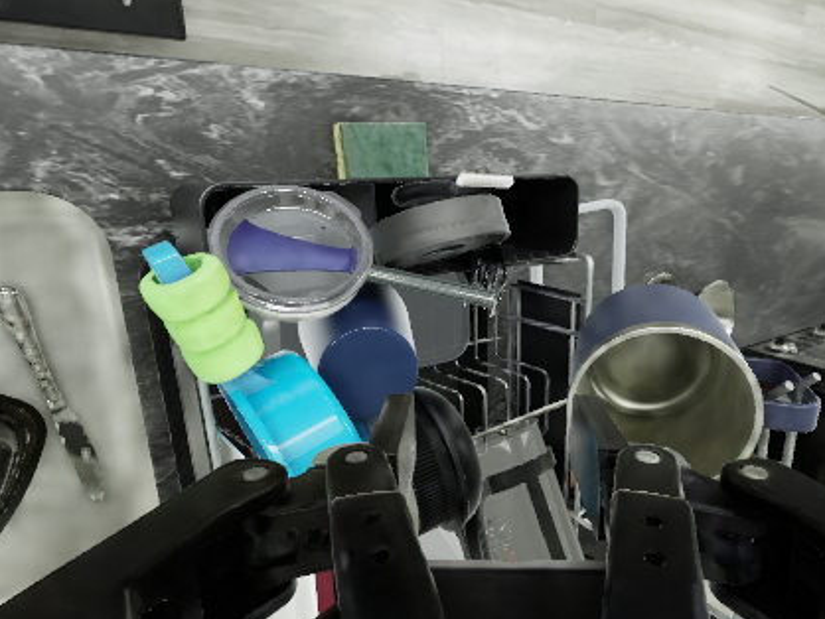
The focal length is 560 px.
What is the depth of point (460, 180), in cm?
30.3
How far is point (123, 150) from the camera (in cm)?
38.1
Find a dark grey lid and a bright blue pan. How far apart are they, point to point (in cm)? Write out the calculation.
Dark grey lid: at (447, 217), depth ≈ 29.8 cm
Bright blue pan: at (285, 426), depth ≈ 27.6 cm
Offset across the image ≈ 13.4 cm
Depth offset = 29.8 - 27.6 = 2.2 cm
Straight-line distance = √(offset across the image² + depth offset²) = √(13.4² + 2.2²) = 13.6 cm
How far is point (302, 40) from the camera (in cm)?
123.4
